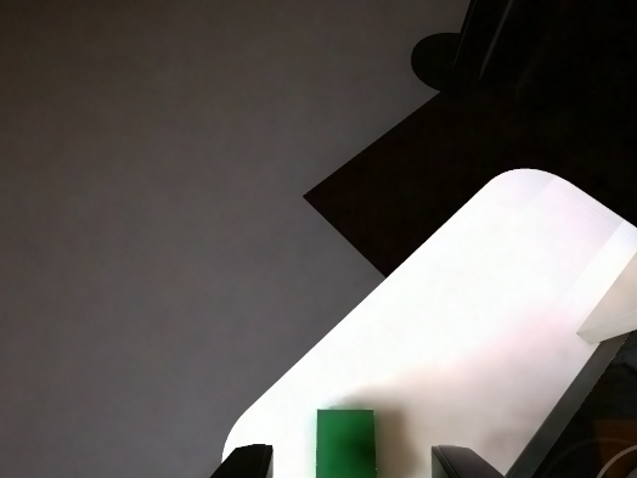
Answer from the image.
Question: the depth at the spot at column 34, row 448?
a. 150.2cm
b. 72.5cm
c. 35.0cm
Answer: b

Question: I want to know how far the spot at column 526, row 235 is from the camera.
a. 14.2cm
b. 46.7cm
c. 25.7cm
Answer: c

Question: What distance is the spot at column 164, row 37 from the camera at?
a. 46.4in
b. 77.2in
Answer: a

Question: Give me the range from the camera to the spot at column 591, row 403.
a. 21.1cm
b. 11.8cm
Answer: a

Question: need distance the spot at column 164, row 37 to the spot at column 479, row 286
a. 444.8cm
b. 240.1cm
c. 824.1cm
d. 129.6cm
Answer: d

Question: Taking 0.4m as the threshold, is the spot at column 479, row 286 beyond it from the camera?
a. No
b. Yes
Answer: a

